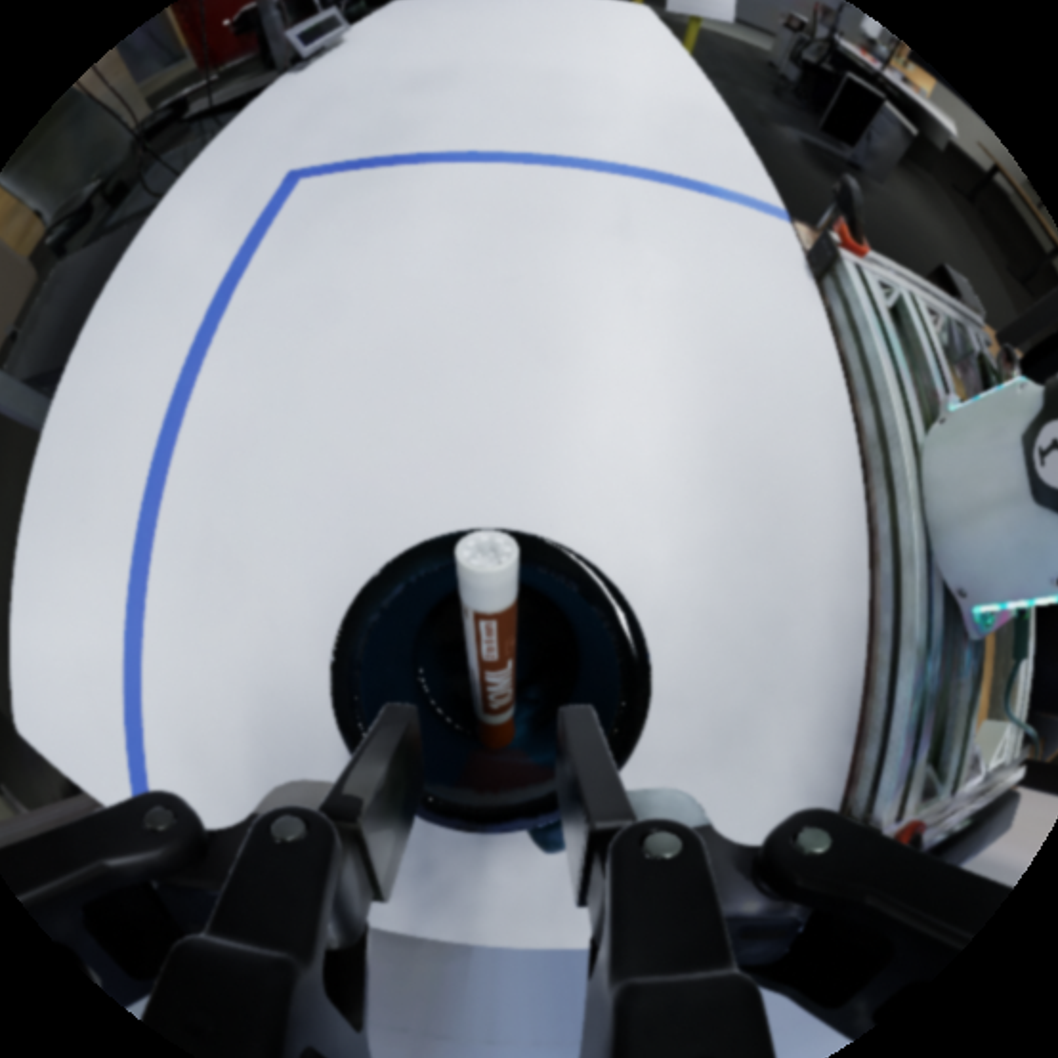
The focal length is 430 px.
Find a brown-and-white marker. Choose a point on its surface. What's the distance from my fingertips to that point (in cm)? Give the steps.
Where the fingertips would meet: pixel (489, 745), depth ~ 8.3 cm
Brown-and-white marker: pixel (491, 552), depth ~ 12.8 cm
Forward = object depth - fingertip depth = 12.8 - 8.3 = 4.5 cm
Right of the fingertips ~ -0.1 cm
Down from the fingertips ~ -3.9 cm
Total distance = sqrt(forward**2 + right**2 + down**2) = sqrt(4.5**2 + (-0.1)**2 + (-3.9)**2) = 6.0 cm
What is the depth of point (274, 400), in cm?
24.5
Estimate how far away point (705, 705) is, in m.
0.21
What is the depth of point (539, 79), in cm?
34.2
